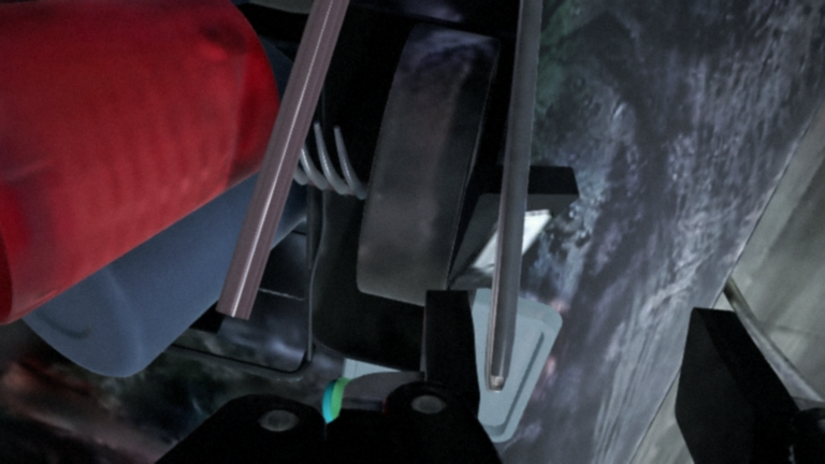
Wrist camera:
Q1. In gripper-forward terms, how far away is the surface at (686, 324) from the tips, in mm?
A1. 368 mm ahead.

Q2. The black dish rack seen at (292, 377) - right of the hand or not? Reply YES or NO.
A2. NO

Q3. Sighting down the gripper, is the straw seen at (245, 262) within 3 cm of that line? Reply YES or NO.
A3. NO

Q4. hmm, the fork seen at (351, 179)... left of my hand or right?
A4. The fork seen at (351, 179)? left.

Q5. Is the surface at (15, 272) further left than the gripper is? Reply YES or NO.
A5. YES

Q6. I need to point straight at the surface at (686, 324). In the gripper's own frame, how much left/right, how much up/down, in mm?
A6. In the end effector's frame, pointing the fingers straight at the surface at (686, 324) calls for a shift of 125 mm right and 166 mm down.

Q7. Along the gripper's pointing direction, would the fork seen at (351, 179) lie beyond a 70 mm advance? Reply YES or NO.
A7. YES

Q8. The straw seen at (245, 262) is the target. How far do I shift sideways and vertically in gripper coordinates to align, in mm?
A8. Move the gripper 72 mm left and 16 mm down.

